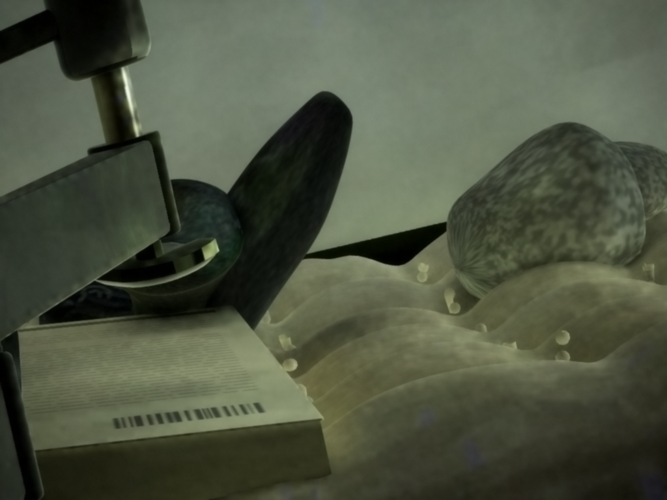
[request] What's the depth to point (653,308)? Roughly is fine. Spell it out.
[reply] sixty-two centimetres
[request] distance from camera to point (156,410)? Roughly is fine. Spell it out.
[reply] fifty-six centimetres
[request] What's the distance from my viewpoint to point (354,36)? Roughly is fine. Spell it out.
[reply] ninety-three centimetres
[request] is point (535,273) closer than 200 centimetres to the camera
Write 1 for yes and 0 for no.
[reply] 1
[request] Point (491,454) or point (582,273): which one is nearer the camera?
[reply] point (491,454)
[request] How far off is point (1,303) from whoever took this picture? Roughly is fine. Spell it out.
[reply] thirty-eight centimetres
